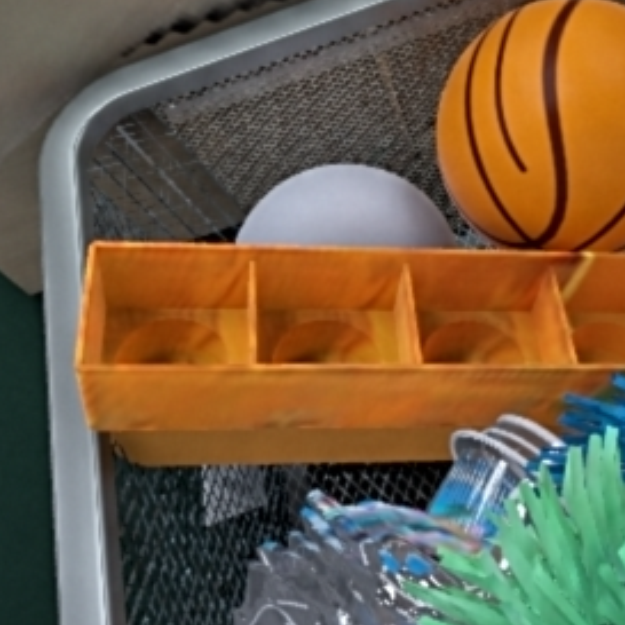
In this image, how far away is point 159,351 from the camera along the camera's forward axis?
8.44 inches

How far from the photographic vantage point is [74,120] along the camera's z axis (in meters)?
0.24

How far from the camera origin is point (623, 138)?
18.7 centimetres

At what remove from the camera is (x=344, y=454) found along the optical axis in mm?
207

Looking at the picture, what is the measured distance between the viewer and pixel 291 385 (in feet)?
0.60

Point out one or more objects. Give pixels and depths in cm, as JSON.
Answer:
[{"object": "orange toy basketball", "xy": [541, 143], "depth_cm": 19.0}, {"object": "grey mesh bin", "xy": [97, 573], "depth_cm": 18.1}]

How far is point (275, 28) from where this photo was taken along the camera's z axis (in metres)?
0.23

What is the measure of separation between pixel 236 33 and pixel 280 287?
6.9cm

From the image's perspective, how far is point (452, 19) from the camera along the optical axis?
231 mm

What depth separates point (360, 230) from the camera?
219 mm

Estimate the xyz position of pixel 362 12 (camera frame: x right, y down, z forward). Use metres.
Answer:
(0.012, -0.070, 0.226)

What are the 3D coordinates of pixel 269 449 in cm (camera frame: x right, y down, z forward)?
(-0.9, 2.9, 20.3)
